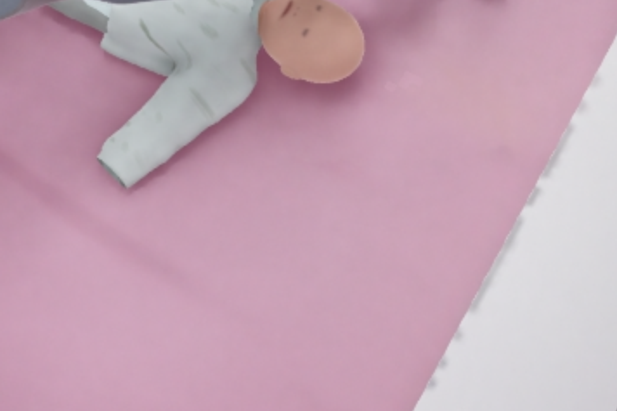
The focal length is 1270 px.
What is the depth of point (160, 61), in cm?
158.1
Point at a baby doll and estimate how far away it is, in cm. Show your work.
Location: (319, 44)
Edge pixels: (260, 36), (363, 39)
Size in pixels = √((363 - 260)² + (39 - 36)²) = 103 px
Actual size ≈ 12.4 cm
Distance = focal length × actual size / size in pixels = 1270 × 12.4 / 103 = 152.9 cm
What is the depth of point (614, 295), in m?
0.919
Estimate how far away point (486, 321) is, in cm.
91.5
